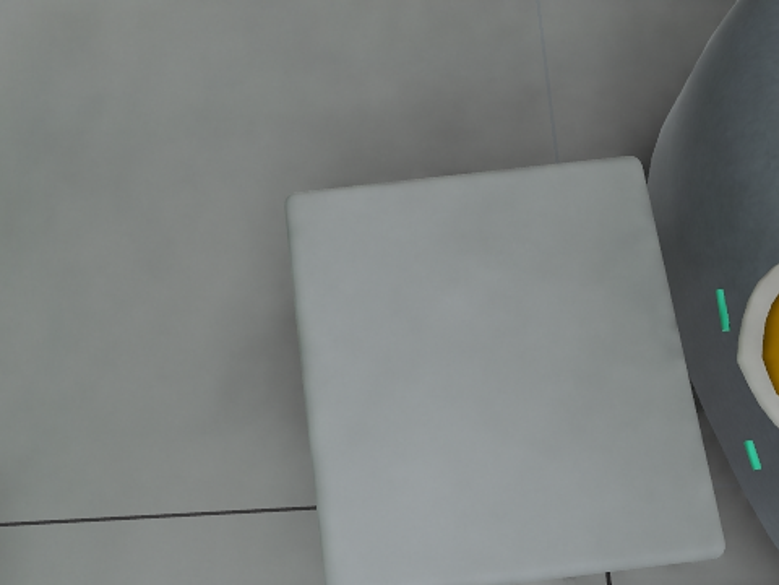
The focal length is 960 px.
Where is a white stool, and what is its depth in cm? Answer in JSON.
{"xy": [464, 324], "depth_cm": 57.9}
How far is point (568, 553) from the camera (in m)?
0.542
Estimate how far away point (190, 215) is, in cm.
79.4
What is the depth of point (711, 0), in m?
0.851
